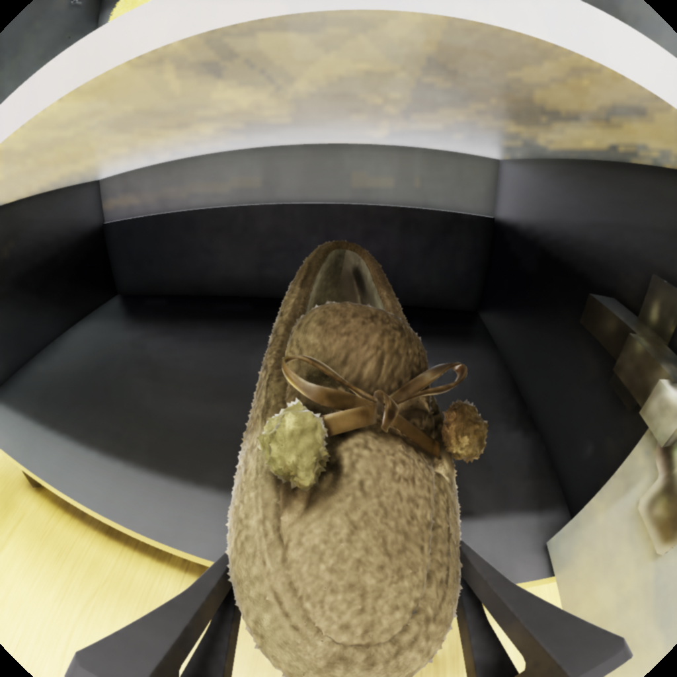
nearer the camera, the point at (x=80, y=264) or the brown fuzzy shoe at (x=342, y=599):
The brown fuzzy shoe at (x=342, y=599)
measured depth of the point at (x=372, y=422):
10 centimeters
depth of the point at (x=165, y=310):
35 centimeters
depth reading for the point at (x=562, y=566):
9 centimeters
